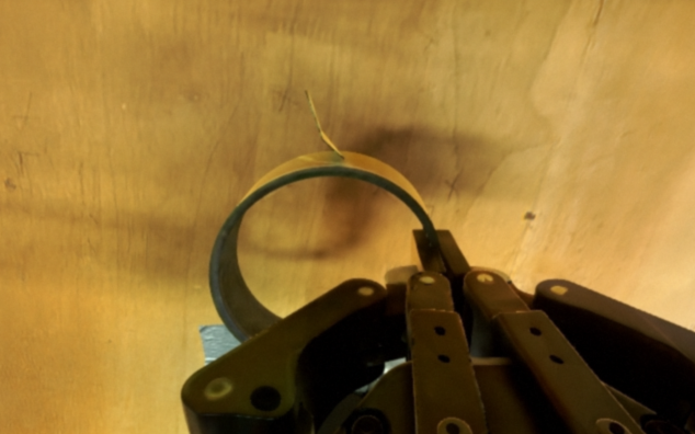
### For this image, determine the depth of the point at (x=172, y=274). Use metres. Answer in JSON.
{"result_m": 0.239}

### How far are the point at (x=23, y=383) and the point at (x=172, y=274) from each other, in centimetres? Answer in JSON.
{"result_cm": 12.2}

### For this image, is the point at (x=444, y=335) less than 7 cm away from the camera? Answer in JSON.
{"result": false}

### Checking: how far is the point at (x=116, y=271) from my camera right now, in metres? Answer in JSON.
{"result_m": 0.236}

